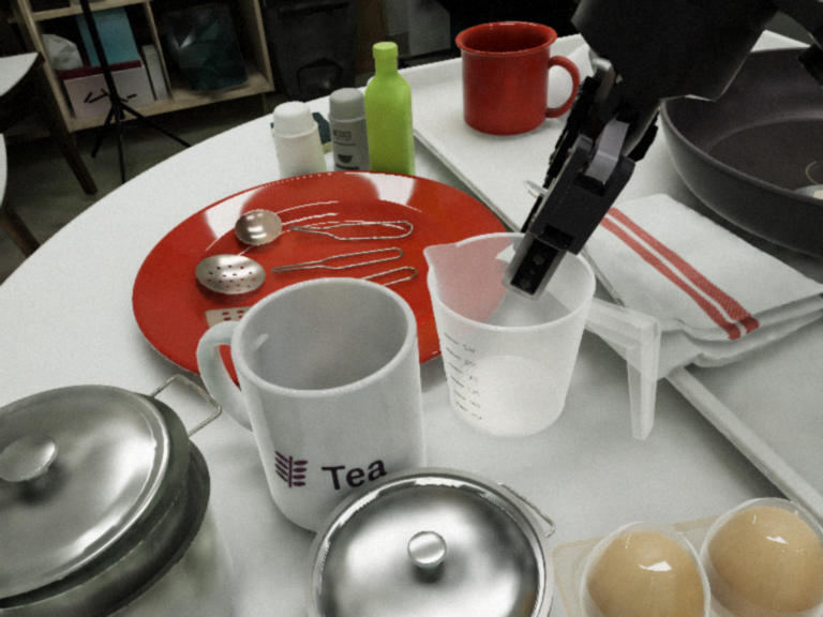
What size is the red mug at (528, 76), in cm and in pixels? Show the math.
Real size ≈ 10.5 cm
Opposite edges: (462, 83), (578, 71)
Size in the image = √((578 − 462)² + (83 − 71)²) = 117 px
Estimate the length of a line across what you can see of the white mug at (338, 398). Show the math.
Real size ≈ 10.0 cm
Opposite edges: (275, 292), (385, 475)
Size in the image = √((385 − 275)² + (475 − 292)²) = 214 px
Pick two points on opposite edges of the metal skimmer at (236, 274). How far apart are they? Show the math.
Real size ≈ 4.7 cm
Opposite edges: (196, 274), (265, 274)
Size in the image = 265 − 196 = 69 px
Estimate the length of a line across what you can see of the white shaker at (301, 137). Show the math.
Real size ≈ 3.7 cm
Opposite edges: (274, 142), (319, 135)
Size in the image = √((319 − 274)² + (142 − 135)²) = 46 px
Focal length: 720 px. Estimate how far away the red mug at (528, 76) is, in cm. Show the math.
Distance from the camera = focal length × real size / size in the image = 720 × 10.5 / 117 = 64.6 cm
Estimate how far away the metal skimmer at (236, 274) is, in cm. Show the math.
Distance from the camera = focal length × real size / size in the image = 720 × 4.7 / 69 = 49.0 cm
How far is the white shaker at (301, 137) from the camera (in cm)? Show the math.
Distance from the camera = focal length × real size / size in the image = 720 × 3.7 / 46 = 57.9 cm
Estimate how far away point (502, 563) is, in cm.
28.3
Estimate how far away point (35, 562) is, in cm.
23.6
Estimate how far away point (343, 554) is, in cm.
29.2
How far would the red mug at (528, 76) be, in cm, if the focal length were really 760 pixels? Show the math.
Distance from the camera = focal length × real size / size in the image = 760 × 10.5 / 117 = 68.2 cm
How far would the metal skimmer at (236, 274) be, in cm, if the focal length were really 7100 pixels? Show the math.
Distance from the camera = focal length × real size / size in the image = 7100 × 4.7 / 69 = 483.6 cm
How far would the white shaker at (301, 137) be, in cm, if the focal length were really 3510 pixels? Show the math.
Distance from the camera = focal length × real size / size in the image = 3510 × 3.7 / 46 = 282.3 cm
